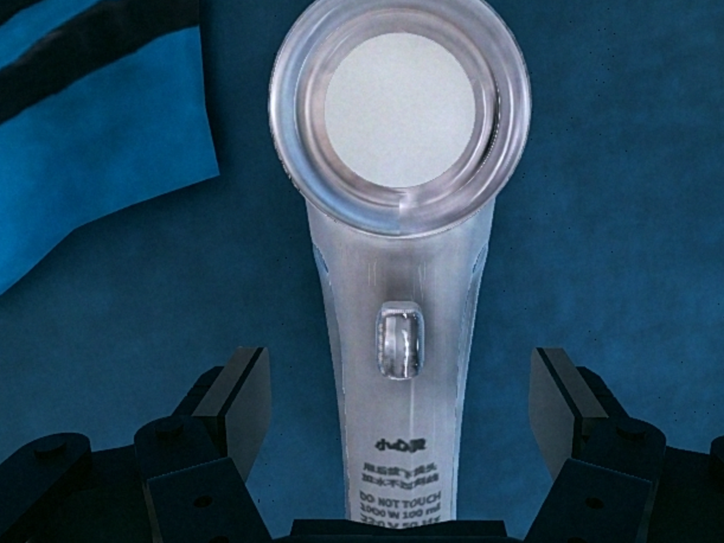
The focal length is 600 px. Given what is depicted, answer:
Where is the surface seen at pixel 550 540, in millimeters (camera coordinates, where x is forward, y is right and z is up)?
(75, 24, -33)

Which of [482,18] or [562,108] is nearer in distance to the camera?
[482,18]

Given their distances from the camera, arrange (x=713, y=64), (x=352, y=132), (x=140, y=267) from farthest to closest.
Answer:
(x=140, y=267) → (x=713, y=64) → (x=352, y=132)

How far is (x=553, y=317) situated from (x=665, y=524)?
0.460 ft

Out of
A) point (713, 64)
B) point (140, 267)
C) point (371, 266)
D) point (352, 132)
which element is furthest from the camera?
point (140, 267)

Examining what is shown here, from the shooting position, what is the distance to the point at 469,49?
0.119 m

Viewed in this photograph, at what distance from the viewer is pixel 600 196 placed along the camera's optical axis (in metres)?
0.224

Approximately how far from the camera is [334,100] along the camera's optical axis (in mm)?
116

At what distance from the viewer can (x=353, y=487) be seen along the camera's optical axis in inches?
6.53

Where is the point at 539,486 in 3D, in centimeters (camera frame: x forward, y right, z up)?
(26.0, 7.7, -9.3)

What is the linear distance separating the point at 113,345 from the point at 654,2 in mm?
246

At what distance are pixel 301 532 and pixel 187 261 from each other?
0.170 m

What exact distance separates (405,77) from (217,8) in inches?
5.15

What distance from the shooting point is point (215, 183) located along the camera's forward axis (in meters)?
0.233

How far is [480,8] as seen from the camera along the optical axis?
0.388ft

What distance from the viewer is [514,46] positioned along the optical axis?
0.121m

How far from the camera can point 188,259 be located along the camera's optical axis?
24.2cm

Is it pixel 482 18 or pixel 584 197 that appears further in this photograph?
pixel 584 197

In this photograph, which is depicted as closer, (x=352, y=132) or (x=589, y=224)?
(x=352, y=132)

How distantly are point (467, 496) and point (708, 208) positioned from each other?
0.155 m

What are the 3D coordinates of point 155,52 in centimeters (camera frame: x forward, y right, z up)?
(21.5, -7.3, 7.8)

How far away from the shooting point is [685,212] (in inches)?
8.81

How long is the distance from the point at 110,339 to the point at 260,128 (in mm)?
107
